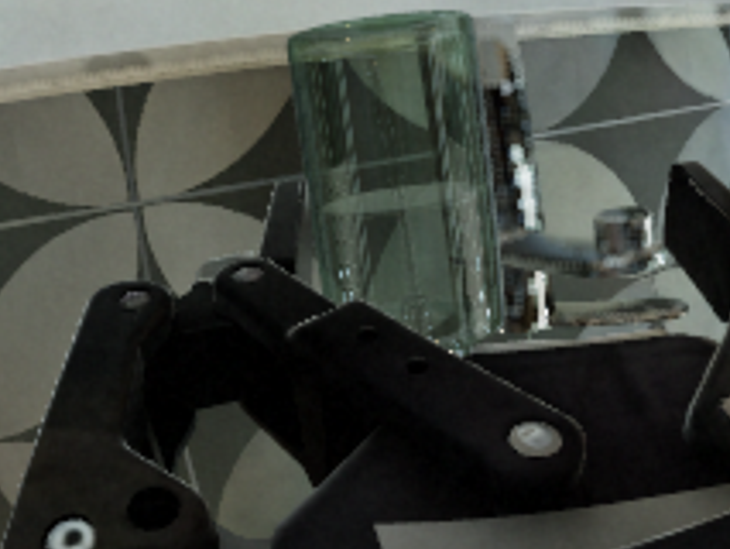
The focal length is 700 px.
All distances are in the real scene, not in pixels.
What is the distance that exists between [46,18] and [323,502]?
0.194 meters

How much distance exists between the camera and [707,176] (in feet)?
0.468

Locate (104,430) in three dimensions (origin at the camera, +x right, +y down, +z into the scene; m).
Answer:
(-0.033, 0.021, 0.085)

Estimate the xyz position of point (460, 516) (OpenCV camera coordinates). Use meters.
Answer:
(0.010, 0.026, 0.073)

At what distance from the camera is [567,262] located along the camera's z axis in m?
0.269

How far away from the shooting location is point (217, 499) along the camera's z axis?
1.287 ft

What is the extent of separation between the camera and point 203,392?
11.7 centimetres

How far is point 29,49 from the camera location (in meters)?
0.204

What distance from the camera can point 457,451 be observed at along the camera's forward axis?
7.6 centimetres

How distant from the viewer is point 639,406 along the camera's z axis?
0.279 ft

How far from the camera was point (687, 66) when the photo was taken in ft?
1.517

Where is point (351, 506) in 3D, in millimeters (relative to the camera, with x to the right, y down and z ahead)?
(-2, 26, 76)

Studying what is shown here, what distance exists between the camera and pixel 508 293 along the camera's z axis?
1.086ft
